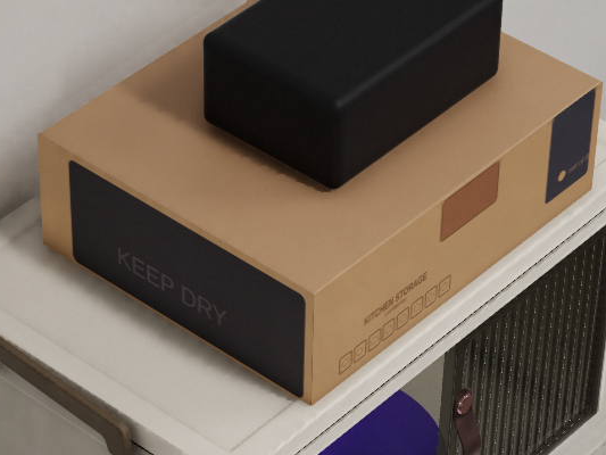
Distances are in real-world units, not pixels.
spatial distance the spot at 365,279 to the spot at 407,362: 0.3 feet.
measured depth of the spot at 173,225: 6.0 feet.
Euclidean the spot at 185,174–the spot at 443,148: 0.6 feet.
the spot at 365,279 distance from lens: 5.9 feet.
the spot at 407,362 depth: 6.2 feet.
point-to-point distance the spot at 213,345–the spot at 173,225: 0.3 feet.
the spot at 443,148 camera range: 6.2 feet.
